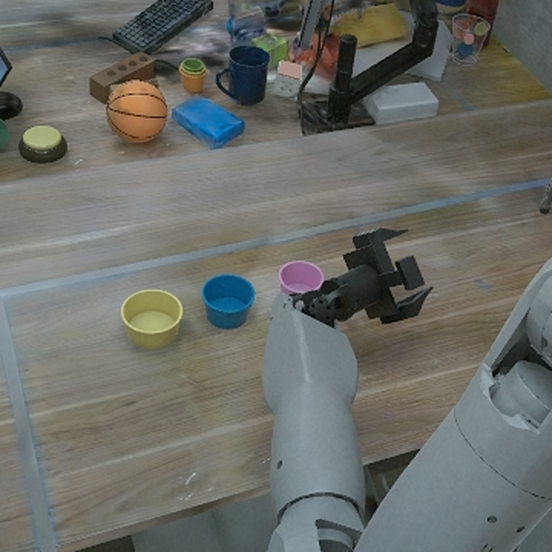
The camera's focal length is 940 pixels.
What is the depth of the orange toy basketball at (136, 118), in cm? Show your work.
Actual span ≈ 11.8 cm
Edges: (136, 79), (136, 142)
Span in the image = 142 - 79 = 63 px
Distance = focal length × actual span / span in the image = 940 × 11.8 / 63 = 176.1 cm
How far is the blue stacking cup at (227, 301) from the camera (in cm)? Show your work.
Actual span ≈ 8.9 cm
Edges: (227, 274), (227, 329)
Span in the image = 329 - 274 = 55 px
Distance = focal length × actual span / span in the image = 940 × 8.9 / 55 = 152.1 cm
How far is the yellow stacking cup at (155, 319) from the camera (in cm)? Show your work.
Actual span ≈ 8.6 cm
Edges: (123, 319), (180, 319)
Span in the image = 180 - 123 = 57 px
Distance = focal length × actual span / span in the image = 940 × 8.6 / 57 = 141.8 cm
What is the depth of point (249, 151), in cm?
177.9
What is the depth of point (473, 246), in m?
1.663
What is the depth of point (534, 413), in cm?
73.4
